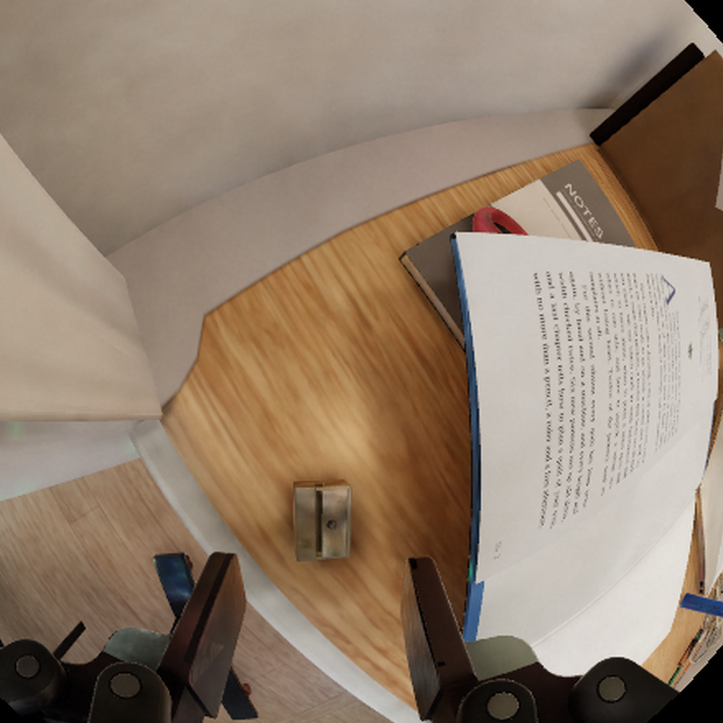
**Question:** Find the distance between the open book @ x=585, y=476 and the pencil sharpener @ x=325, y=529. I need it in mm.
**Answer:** 90 millimetres

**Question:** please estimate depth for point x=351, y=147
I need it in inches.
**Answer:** 5.8 inches

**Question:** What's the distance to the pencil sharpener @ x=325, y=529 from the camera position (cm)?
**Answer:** 10.9 centimetres

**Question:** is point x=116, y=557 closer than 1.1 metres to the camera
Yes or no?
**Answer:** yes

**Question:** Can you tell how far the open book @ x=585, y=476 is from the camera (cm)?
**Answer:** 8.9 centimetres

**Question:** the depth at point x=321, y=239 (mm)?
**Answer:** 135 millimetres

